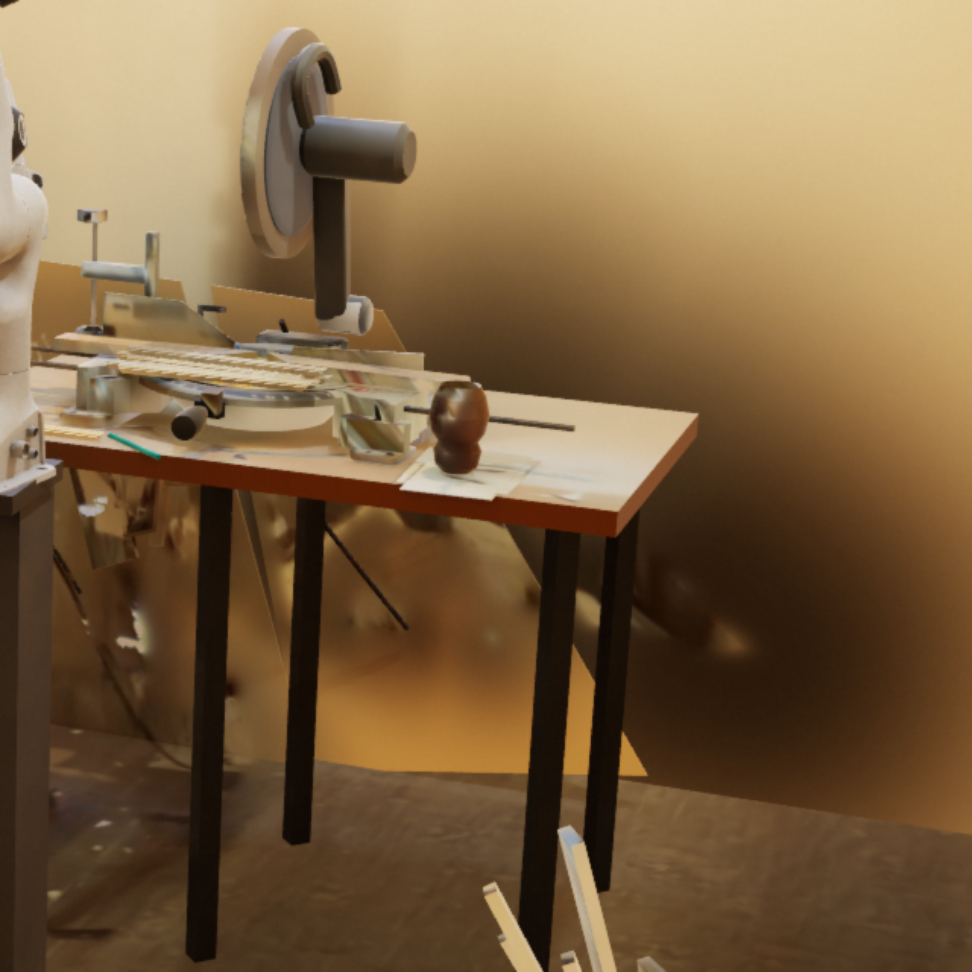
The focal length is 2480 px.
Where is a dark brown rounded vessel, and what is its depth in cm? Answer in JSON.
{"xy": [465, 429], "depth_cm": 339.5}
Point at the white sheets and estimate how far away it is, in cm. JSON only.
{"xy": [503, 480], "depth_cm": 341.6}
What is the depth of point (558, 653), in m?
3.446
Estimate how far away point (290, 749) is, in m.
4.138
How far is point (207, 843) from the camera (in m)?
3.703
